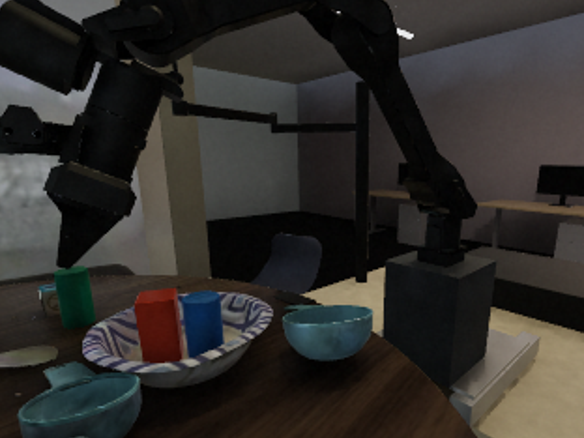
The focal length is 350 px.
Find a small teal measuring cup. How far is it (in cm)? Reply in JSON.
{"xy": [111, 412], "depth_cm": 20.1}
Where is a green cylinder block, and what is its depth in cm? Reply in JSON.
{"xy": [70, 294], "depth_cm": 36.2}
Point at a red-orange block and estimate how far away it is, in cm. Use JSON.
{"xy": [152, 328], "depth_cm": 28.5}
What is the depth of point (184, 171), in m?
1.96
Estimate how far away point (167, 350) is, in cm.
29.4
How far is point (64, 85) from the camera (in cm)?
32.8
